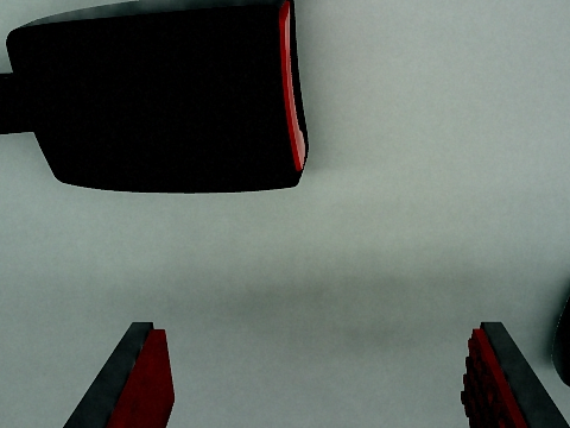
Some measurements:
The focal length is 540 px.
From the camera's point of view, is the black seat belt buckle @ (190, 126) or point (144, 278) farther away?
point (144, 278)
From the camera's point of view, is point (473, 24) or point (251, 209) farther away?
point (251, 209)
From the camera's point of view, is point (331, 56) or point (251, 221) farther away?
point (251, 221)
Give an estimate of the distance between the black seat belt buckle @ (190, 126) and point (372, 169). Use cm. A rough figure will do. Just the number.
7
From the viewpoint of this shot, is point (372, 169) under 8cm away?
No
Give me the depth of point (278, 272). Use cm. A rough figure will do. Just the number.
20
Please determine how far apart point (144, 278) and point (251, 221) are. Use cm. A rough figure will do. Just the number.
5
